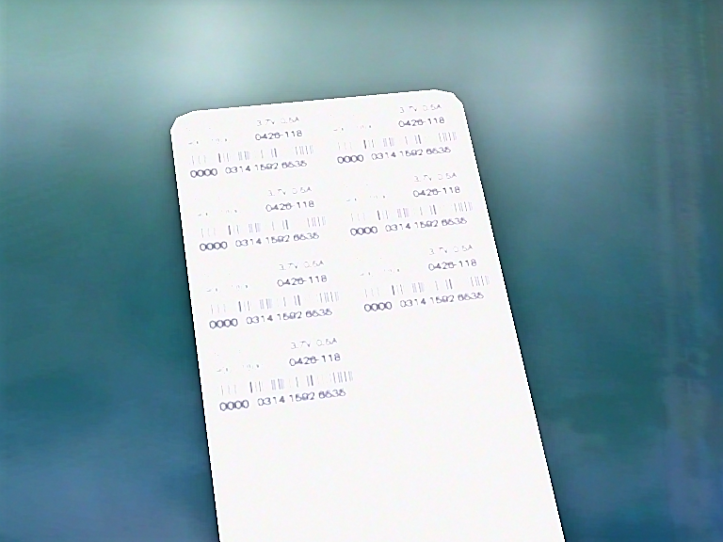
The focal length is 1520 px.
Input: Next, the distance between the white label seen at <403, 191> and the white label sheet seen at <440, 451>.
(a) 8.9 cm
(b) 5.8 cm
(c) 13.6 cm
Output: a
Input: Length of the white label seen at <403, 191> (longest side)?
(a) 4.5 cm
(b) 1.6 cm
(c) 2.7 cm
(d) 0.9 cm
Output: a
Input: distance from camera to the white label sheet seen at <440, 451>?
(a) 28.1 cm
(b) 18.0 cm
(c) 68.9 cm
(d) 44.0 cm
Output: d
